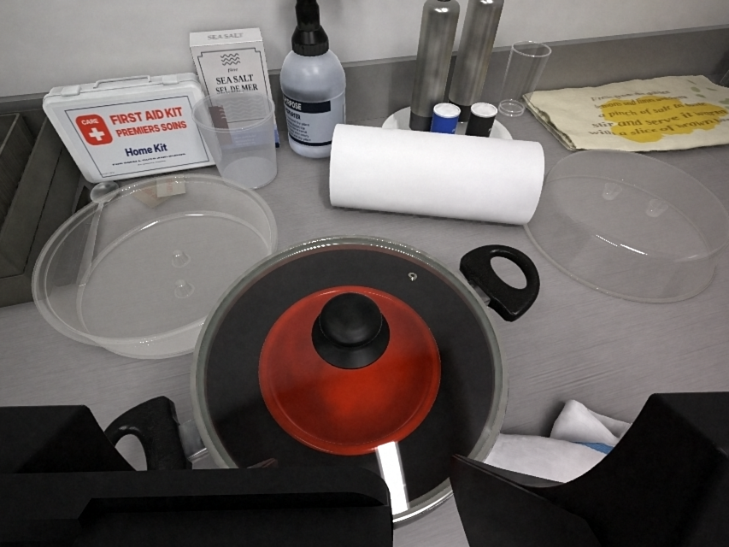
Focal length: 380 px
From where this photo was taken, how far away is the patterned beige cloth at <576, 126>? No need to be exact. 0.71 metres
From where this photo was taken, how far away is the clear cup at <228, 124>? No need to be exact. 0.59 metres
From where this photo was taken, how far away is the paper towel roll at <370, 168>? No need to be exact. 0.50 metres
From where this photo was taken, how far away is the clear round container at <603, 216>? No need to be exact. 0.48 metres
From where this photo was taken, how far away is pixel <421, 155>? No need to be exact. 0.50 metres
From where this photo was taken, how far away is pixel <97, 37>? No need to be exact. 0.53 metres
